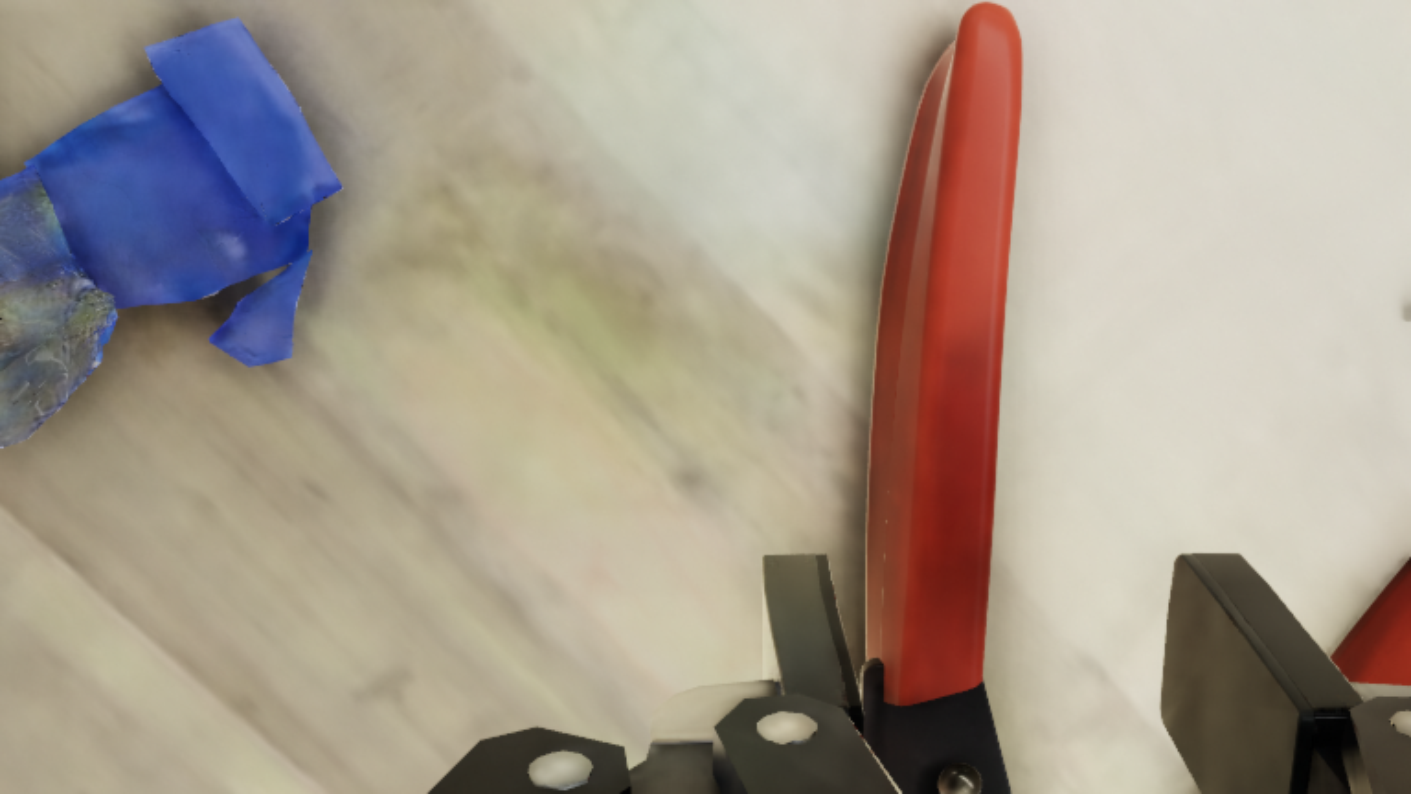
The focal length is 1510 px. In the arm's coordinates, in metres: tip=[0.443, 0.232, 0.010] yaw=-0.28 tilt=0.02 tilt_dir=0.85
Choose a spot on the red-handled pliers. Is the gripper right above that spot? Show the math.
Red-handled pliers: pixel (943, 351)
Going straight down, the gripper lands at: (962, 565)
Error right in the picture ≈ -0.004 m
Error up in the picture ≈ 0.028 m
Picture right, in the arm's axes = (cos(yaw), sin(yaw)) = (cos(-0.28), sin(-0.28)) = (0.961, -0.276)
Picture up, in the arm's axes = (-sin(yaw), cos(yaw)) = (0.276, 0.961)
Move = error right · picture right + error up · picture up = -0.004 · (0.961, -0.276) + 0.028 · (0.276, 0.961) = (0.004, 0.028) m
New position = tip + move = (0.443, 0.232) + (0.004, 0.028) = (0.447, 0.260) m
Length of the move = √(0.004² + 0.028²) = 0.028 m
Lined up (within 0.02 m)? 0.028 ≥ 0.02, so no
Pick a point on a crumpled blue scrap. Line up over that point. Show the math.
Crumpled blue scrap: pixel (175, 215)
Going straight down, the gripper lands at: (962, 565)
Error right in the picture ≈ -0.097 m
Error up in the picture ≈ 0.044 m
Picture right, in the arm's axes = (cos(yaw), sin(yaw)) = (cos(-0.28), sin(-0.28)) = (0.961, -0.276)
Picture up, in the arm's axes = (-sin(yaw), cos(yaw)) = (0.276, 0.961)
Move = error right · picture right + error up · picture up = -0.097 · (0.961, -0.276) + 0.044 · (0.276, 0.961) = (-0.081, 0.069) m
New position = tip + move = (0.443, 0.232) + (-0.081, 0.069) = (0.362, 0.301) m
Length of the move = √((-0.081)² + 0.069²) = 0.106 m
Already lined up (within 0.02 m)? 0.106 ≥ 0.02, so no
